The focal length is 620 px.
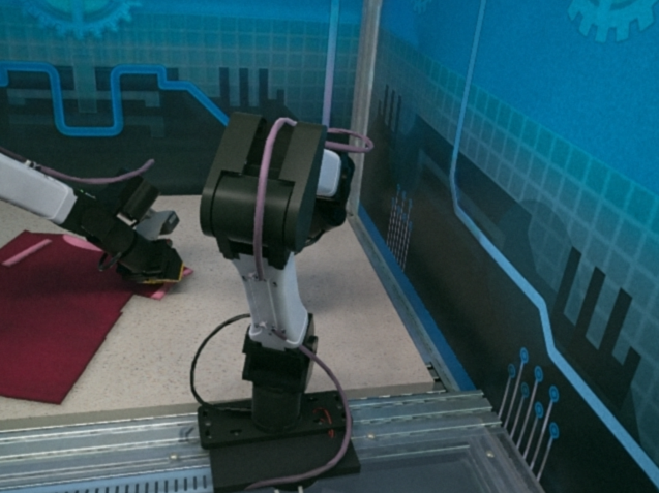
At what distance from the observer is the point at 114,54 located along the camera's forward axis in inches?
51.43

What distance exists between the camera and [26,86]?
129.9cm

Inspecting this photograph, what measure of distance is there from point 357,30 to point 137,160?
0.59 meters

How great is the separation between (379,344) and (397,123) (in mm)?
485

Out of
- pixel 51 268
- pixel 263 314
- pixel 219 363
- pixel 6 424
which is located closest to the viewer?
pixel 263 314

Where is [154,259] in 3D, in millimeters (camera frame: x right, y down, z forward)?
(-291, 22, 1025)

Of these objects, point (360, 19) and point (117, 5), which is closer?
point (117, 5)

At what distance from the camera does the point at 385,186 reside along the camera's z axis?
4.431ft

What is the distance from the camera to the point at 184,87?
53.96 inches

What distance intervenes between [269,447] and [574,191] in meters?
0.48

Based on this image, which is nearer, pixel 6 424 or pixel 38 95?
pixel 6 424

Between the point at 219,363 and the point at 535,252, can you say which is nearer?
the point at 535,252

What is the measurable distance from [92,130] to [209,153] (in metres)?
0.26

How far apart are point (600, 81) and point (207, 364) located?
653 millimetres

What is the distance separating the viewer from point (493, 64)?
0.87 m

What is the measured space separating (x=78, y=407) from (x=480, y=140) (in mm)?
683

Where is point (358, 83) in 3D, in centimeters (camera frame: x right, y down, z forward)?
(6.7, -37.7, 142.2)

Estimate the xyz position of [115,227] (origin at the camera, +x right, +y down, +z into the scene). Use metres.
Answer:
(-0.329, -0.029, 0.947)

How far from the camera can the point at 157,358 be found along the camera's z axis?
36.89 inches

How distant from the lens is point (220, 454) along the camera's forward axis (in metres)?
0.76

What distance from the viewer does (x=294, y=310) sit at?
705 mm

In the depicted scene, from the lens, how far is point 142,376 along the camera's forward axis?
2.946 ft

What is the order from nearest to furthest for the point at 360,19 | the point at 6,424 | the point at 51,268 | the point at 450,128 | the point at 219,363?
the point at 6,424
the point at 219,363
the point at 450,128
the point at 51,268
the point at 360,19
